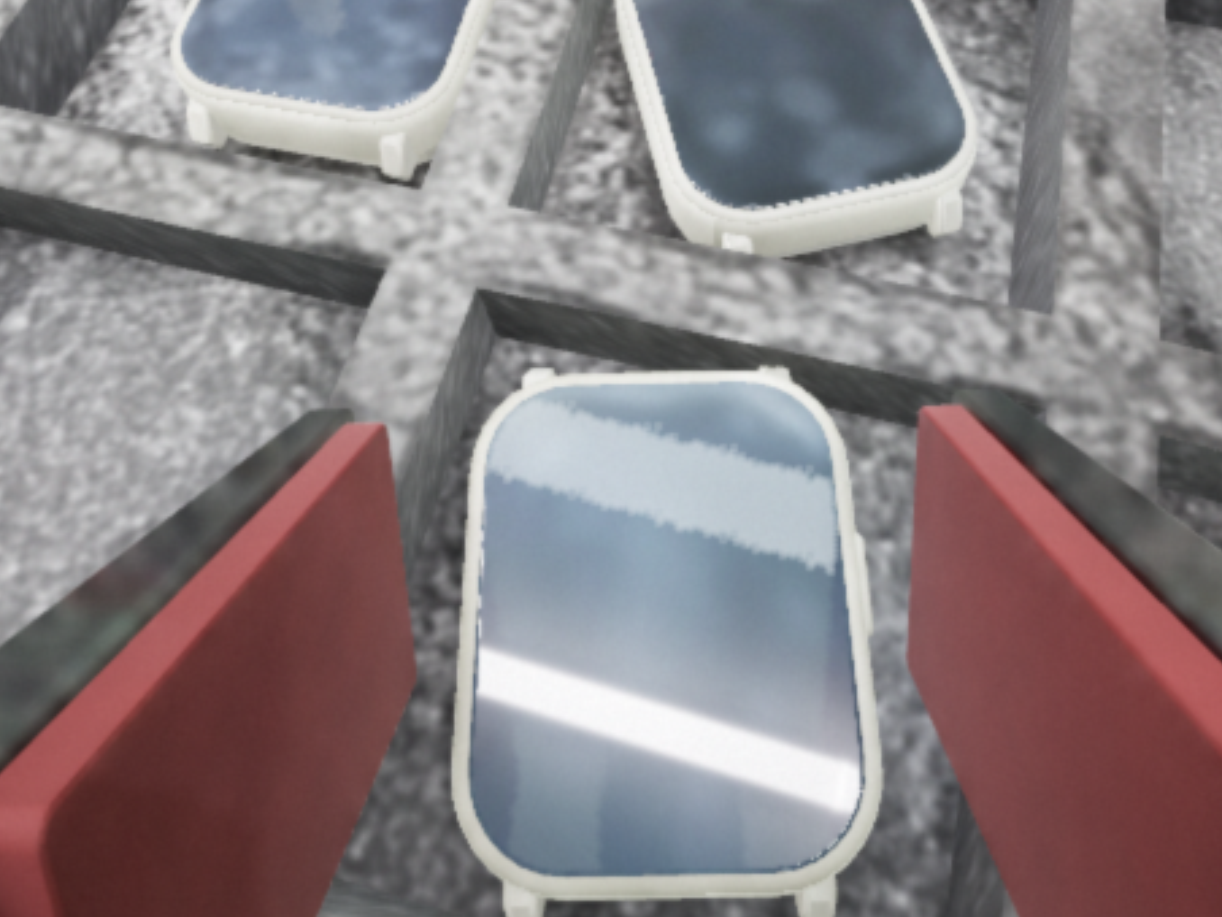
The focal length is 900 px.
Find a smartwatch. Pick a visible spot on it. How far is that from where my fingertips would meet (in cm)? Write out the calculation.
Where the fingertips would meet: pixel (657, 546), depth ≈ 7.4 cm
Smartwatch: pixel (725, 528), depth ≈ 8.6 cm
Forward = object depth − fingertip depth = 8.6 − 7.4 = 1.2 cm
Right of the fingertips ≈ 0.7 cm
Down from the fingertips ≈ 0.1 cm
Straight-line distance = √(forward² + right² + down²) = √(1.2² + 0.7² + 0.1²) = 1.4 cm
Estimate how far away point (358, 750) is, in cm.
6.2
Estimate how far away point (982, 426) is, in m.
0.06
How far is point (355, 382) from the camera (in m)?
0.09
